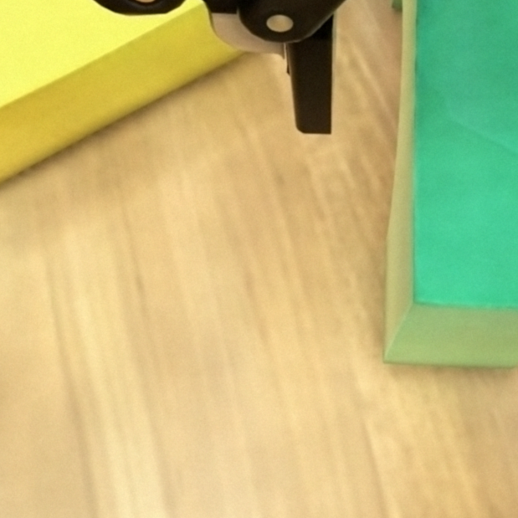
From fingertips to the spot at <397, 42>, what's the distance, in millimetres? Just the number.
101
